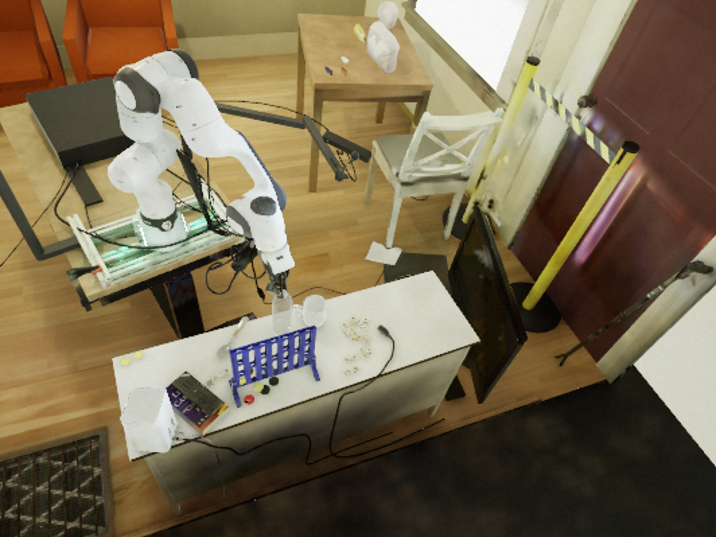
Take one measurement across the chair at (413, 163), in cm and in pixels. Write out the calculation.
Real span ≈ 57.2 cm
Edge pixels: (372, 144), (465, 187)
Span in the image = √((465 - 372)² + (187 - 144)²) = 102 px
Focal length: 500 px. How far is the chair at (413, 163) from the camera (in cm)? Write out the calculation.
Depth = focal length × real span / span in the image = 500 × 57.2 / 102 = 280.4 cm
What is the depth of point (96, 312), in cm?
244.7
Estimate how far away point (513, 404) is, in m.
2.37
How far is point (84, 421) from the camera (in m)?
2.10
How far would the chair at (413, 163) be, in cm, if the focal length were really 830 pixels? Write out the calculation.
Depth = focal length × real span / span in the image = 830 × 57.2 / 102 = 465.5 cm
